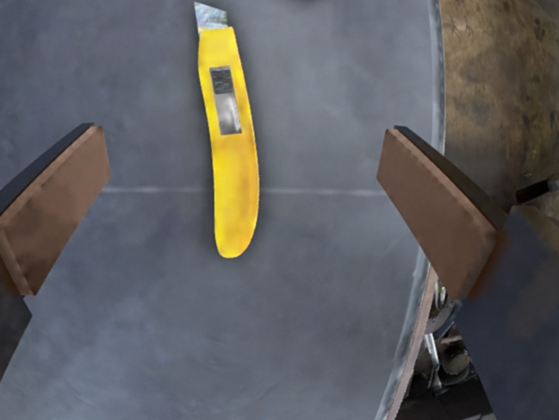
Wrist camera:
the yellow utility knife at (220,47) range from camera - 0.17 m.
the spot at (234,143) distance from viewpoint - 0.18 m.
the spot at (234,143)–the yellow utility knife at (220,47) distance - 0.05 m.
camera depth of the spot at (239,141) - 0.18 m.
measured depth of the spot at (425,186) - 0.07 m.
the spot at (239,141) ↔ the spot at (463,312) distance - 0.14 m.
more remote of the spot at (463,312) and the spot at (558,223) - The spot at (558,223).
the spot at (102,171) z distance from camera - 0.08 m.
